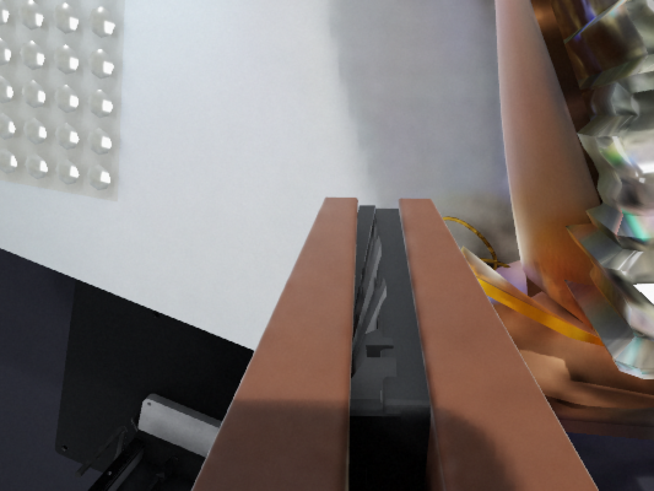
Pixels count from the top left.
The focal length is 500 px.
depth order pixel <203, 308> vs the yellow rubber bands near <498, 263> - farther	pixel <203, 308>
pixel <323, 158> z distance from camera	25 centimeters
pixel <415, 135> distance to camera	23 centimeters
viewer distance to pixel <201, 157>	26 centimeters
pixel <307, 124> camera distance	24 centimeters
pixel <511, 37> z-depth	14 centimeters
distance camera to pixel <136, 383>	81 centimeters
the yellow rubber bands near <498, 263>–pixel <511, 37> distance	12 centimeters
